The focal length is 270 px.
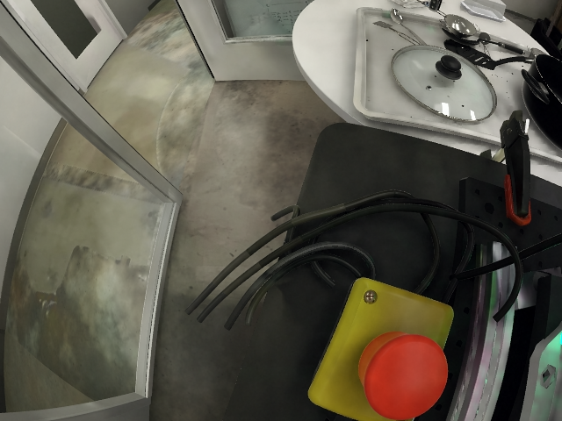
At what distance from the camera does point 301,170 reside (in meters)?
1.238

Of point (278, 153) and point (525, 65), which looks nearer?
point (525, 65)

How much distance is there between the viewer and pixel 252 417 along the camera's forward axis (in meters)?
0.163

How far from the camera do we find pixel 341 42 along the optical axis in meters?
0.538

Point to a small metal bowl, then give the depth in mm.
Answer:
(466,24), 477 mm

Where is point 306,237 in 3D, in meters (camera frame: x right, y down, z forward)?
(0.018, 0.019, 0.188)

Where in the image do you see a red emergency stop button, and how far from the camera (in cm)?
(398, 372), 8.3 cm

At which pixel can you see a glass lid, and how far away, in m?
(433, 72), 0.414 m

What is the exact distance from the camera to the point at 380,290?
13.6 centimetres

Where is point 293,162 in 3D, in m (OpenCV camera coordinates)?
(0.061, -0.230, 1.262)

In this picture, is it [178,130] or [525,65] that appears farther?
[178,130]

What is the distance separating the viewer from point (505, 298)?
13.5 cm

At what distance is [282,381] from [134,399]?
3.771ft

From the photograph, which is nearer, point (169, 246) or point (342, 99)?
point (342, 99)

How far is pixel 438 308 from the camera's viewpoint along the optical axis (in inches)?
4.92

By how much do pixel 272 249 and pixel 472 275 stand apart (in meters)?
0.988

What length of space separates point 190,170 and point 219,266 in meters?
0.556

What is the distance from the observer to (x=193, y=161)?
137.8 cm

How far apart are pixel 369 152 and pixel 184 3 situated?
1443mm

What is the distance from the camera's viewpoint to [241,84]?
5.133ft

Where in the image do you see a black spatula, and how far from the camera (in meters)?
[472,52], 0.461 meters
